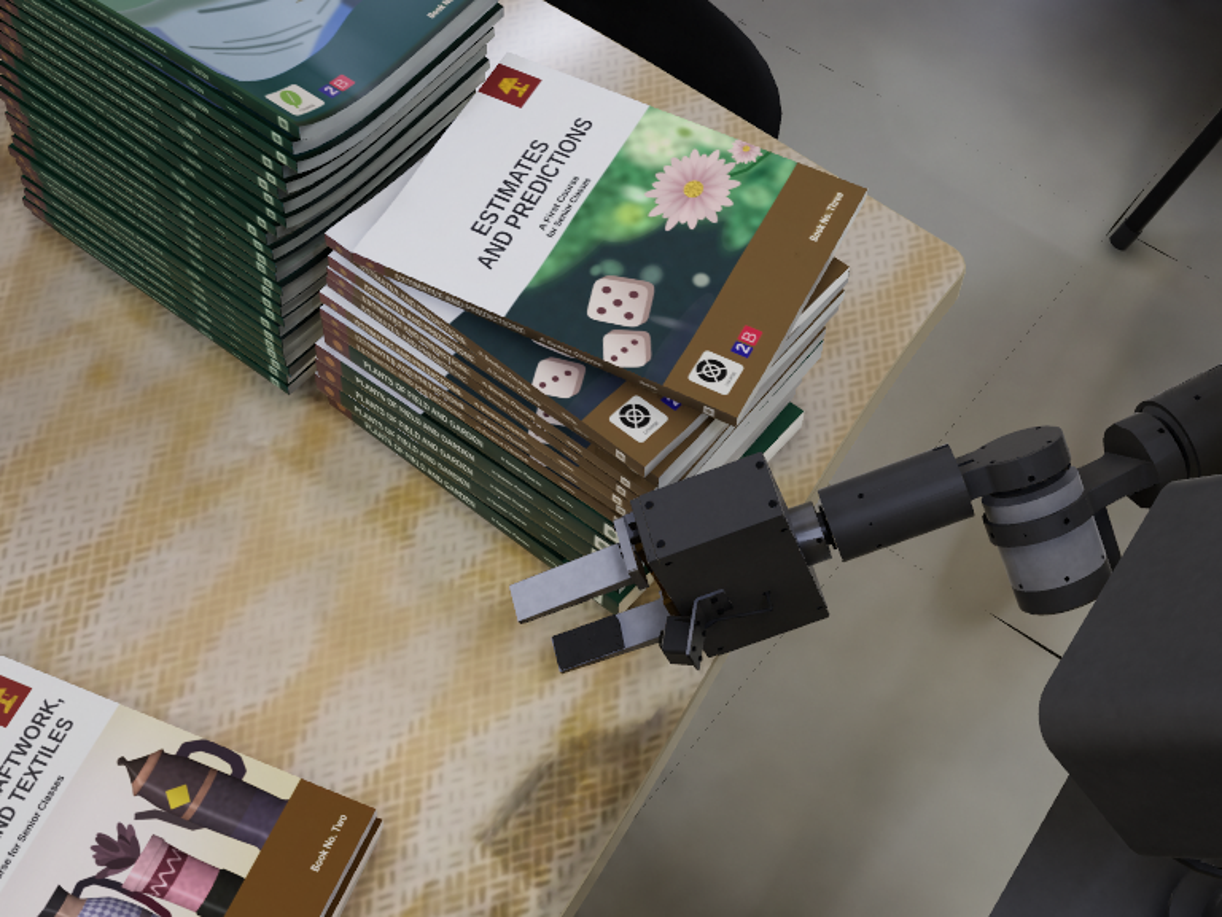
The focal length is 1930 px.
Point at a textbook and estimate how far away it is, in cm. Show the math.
Pixel: (497, 225)
Edge pixels: (432, 149), (803, 309)
Size in pixels = √((803 - 432)² + (309 - 149)²) = 404 px
Real size ≈ 27.2 cm
Depth = focal length · real size / size in pixels = 1930 · 27.2 / 404 = 129.9 cm
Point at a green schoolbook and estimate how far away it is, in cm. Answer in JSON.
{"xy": [191, 209], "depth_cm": 132.3}
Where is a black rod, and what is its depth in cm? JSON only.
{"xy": [1155, 201], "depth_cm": 241.9}
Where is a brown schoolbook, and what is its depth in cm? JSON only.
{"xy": [465, 390], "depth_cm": 124.9}
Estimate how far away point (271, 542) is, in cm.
133.4
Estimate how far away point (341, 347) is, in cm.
131.8
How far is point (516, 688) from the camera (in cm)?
127.7
